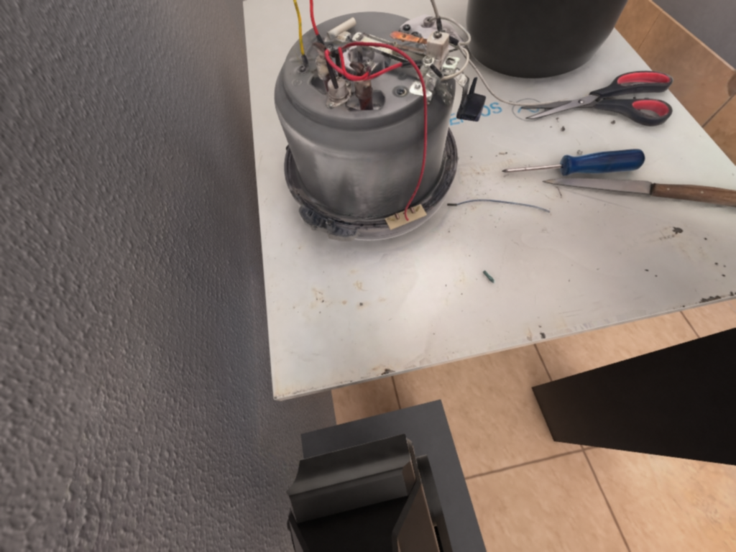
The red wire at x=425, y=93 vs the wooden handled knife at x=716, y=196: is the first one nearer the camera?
yes

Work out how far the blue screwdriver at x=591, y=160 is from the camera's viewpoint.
approx. 377 millimeters

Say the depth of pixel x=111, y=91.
approx. 334 millimeters

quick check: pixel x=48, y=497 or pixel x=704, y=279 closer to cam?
pixel x=48, y=497

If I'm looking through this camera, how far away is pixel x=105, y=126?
approx. 312 millimeters

